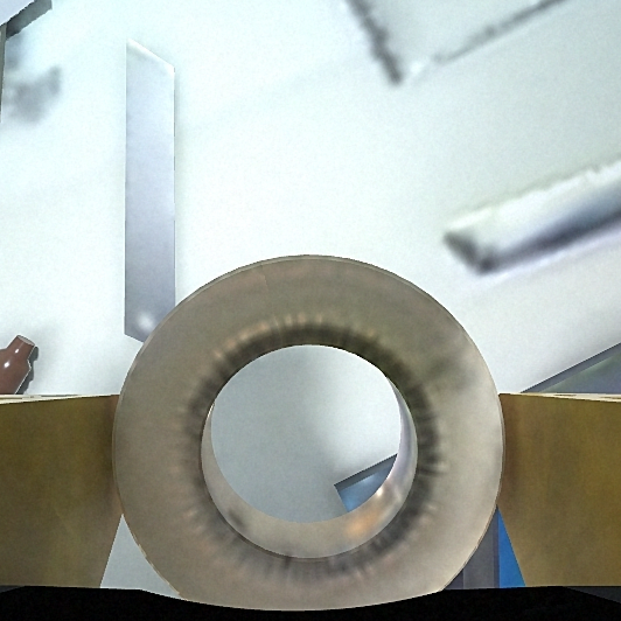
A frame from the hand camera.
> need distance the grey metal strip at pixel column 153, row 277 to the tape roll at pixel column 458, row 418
~140mm
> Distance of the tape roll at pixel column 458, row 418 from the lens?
~91mm
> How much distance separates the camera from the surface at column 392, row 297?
~89mm
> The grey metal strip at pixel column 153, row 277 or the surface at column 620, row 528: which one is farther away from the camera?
the grey metal strip at pixel column 153, row 277
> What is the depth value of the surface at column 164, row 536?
~90mm
